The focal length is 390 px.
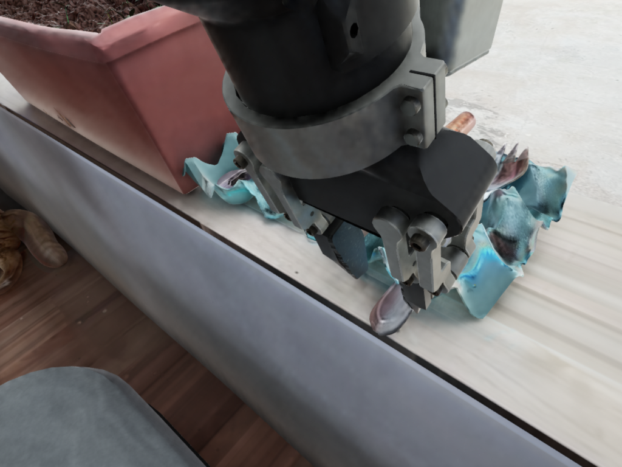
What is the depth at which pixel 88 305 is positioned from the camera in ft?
3.213

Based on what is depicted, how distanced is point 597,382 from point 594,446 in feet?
0.123

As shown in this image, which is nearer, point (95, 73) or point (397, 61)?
point (397, 61)

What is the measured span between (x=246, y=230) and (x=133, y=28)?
0.173m

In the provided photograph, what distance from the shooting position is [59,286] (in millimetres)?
1040

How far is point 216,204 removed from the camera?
1.261 ft

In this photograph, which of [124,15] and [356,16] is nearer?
[356,16]

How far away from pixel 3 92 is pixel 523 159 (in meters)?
0.818

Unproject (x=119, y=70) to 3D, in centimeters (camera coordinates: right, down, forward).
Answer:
(-13.9, -11.8, 28.6)

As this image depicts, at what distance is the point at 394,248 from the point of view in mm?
130

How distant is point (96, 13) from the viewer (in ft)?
1.597

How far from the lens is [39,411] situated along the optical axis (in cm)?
50.1

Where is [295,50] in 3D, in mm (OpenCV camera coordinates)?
(-3, -37, 80)

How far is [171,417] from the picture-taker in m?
0.755

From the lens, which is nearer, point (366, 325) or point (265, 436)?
point (366, 325)

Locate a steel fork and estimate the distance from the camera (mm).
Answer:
[381, 323], 233 mm

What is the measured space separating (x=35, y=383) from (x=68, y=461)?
143 mm

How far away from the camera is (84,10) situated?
0.483 meters
